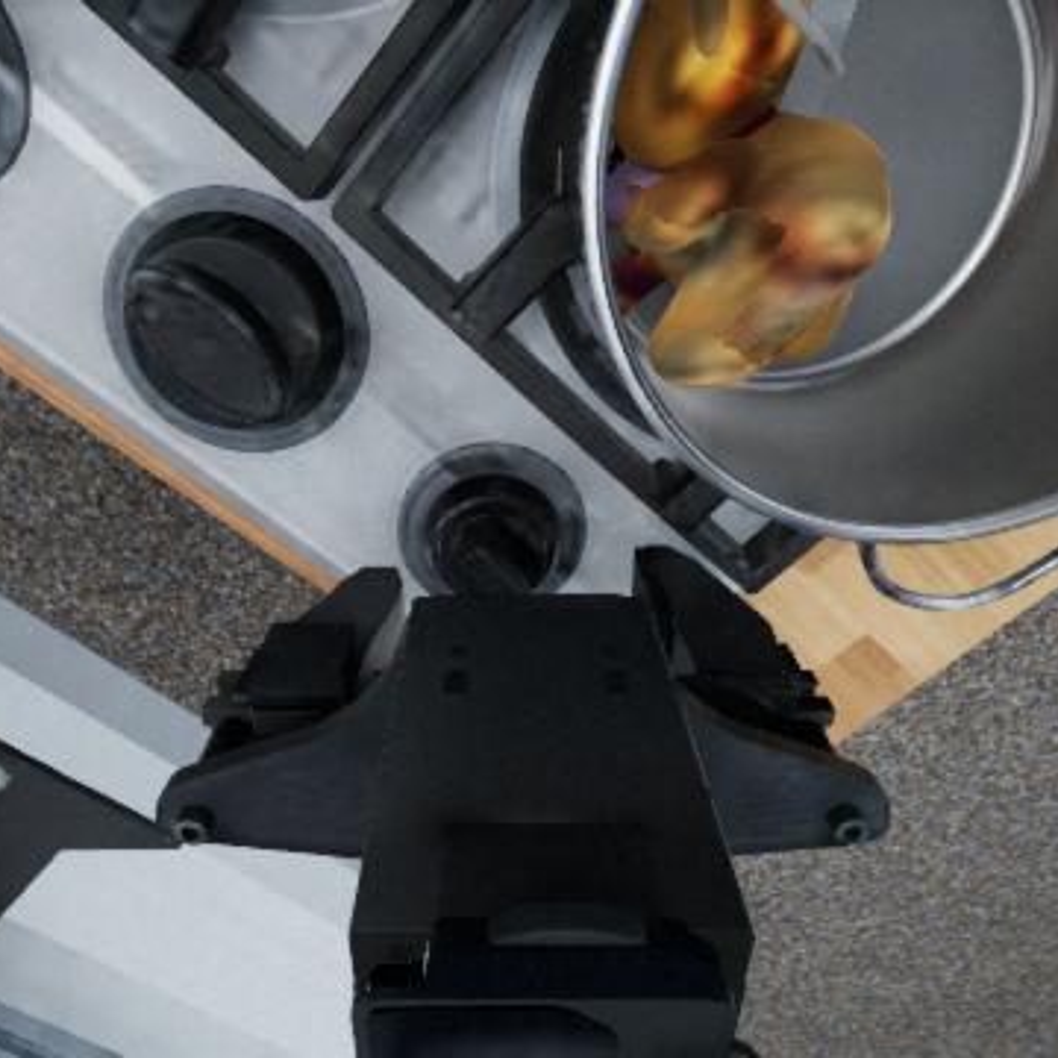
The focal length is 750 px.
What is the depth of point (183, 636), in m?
0.863
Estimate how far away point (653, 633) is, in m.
0.085
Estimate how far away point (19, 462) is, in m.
0.766
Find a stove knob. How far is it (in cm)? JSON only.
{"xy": [492, 542], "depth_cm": 18.2}
